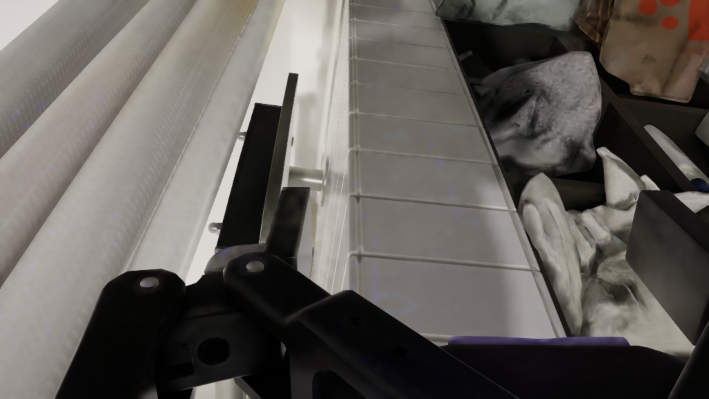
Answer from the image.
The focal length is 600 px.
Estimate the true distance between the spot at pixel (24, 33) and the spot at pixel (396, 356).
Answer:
0.622 metres
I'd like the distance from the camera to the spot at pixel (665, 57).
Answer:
0.883 metres
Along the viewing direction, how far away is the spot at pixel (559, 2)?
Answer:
1.010 metres
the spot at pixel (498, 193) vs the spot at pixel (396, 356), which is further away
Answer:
The spot at pixel (498, 193)
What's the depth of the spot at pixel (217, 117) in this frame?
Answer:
0.509 metres
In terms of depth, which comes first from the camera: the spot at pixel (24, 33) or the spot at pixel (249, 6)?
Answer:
The spot at pixel (24, 33)
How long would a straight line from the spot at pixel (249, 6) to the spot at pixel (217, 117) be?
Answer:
0.536 metres
